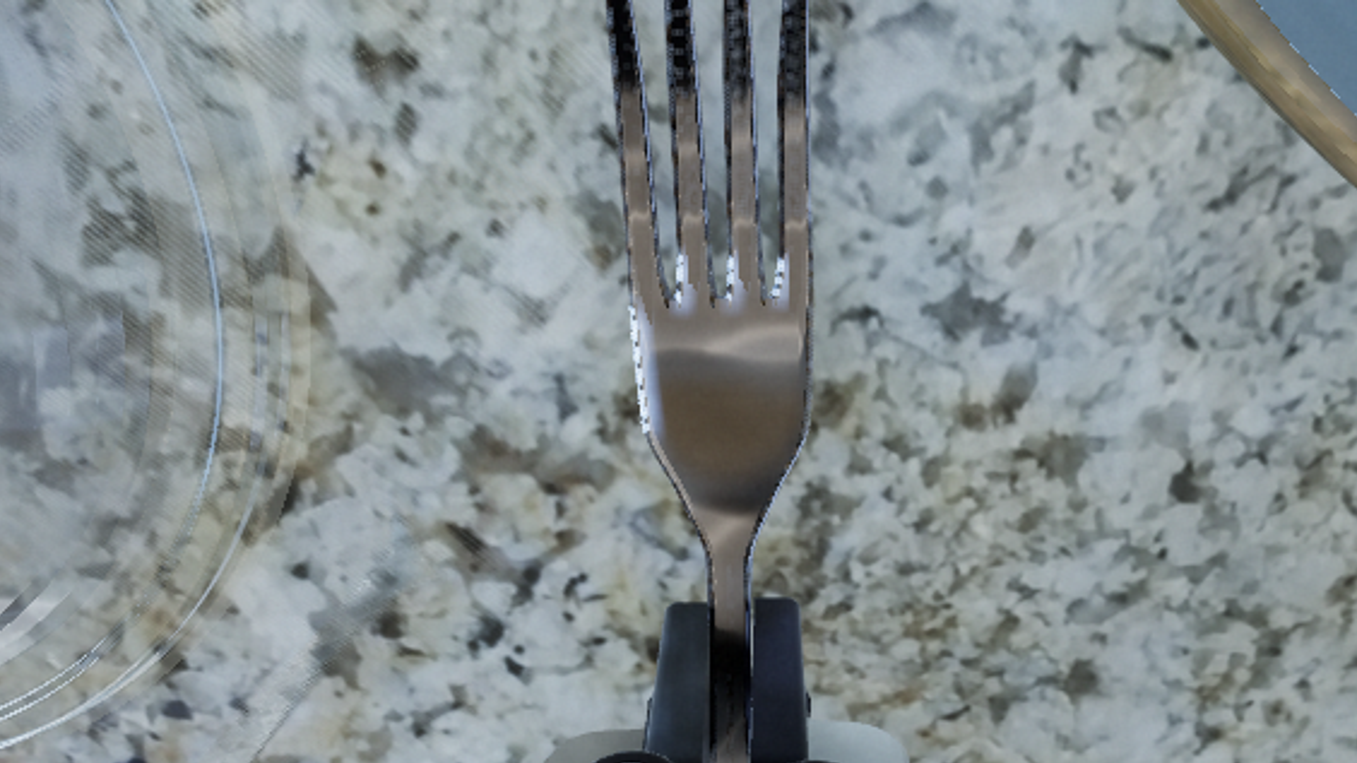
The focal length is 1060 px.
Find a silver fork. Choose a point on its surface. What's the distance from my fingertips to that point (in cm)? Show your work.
Where the fingertips would meet: at (731, 659), depth ≈ 15.3 cm
Silver fork: at (720, 412), depth ≈ 13.7 cm
Forward = object depth − fingertip depth = 13.7 − 15.3 = -1.6 cm
Right of the fingertips ≈ -0.1 cm
Down from the fingertips ≈ -3.5 cm
Straight-line distance = √(forward² + right² + down²) = √((-1.6)² + (-0.1)² + (-3.5)²) = 3.8 cm
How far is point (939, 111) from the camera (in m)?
0.178
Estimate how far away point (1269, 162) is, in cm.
18.2
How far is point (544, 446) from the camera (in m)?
0.200
